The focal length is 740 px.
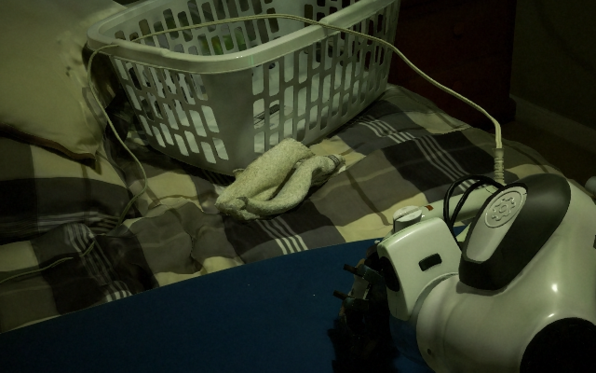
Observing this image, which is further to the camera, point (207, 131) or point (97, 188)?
point (207, 131)

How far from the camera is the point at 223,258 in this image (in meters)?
1.049

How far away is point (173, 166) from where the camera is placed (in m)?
1.287

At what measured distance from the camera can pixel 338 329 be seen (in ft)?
2.795

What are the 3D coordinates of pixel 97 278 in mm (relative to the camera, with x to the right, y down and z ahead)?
(-285, 130, 1051)

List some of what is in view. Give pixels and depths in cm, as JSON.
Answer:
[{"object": "iron power cord", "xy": [498, 165], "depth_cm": 86.2}, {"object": "white laundry basket", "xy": [295, 102], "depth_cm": 127.5}]

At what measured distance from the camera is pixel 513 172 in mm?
1182

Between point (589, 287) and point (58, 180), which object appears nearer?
point (589, 287)

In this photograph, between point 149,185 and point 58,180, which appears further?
point 149,185

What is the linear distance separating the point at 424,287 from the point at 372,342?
136 millimetres

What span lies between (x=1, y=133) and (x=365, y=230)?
58.3cm

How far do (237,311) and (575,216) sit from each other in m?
0.466

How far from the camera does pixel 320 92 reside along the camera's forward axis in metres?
1.318

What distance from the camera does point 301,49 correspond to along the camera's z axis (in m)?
1.224

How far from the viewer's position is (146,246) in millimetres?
1061

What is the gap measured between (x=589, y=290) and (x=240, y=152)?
2.633 ft

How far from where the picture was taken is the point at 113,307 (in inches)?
36.29

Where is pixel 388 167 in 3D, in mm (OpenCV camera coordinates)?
(148, -31, 1202)
